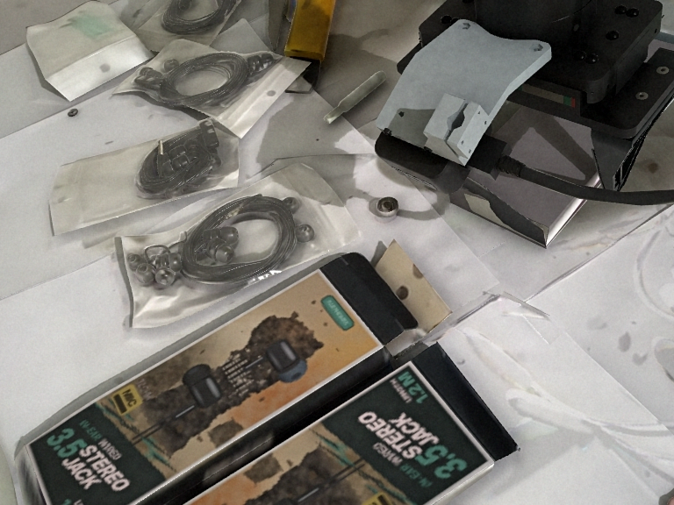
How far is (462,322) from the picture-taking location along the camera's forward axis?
409 mm

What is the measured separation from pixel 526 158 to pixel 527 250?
0.194 feet

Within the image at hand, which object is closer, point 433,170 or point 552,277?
point 433,170

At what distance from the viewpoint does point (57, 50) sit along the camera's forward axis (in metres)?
0.646

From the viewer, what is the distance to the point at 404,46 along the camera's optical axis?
1.892ft

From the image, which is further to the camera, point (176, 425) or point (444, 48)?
point (176, 425)

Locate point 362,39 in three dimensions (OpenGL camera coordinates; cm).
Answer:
(2.0, 16.9, -59.4)

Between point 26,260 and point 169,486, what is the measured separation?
0.221 meters

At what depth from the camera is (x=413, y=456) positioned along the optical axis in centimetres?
34.9

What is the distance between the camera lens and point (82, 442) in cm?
38.7

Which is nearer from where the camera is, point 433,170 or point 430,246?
point 433,170

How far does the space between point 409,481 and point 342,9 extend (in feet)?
1.378

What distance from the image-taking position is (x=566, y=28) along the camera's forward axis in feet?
1.115

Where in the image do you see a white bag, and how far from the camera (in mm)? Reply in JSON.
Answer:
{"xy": [75, 70], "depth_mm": 612}

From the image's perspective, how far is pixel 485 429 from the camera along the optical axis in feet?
1.153

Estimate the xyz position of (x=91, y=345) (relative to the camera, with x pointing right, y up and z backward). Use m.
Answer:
(-0.146, -0.056, -0.451)

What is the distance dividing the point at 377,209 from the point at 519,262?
9.3 centimetres

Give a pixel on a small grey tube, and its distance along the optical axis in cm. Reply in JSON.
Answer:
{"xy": [364, 90], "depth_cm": 54.0}

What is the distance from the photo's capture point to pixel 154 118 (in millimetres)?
581
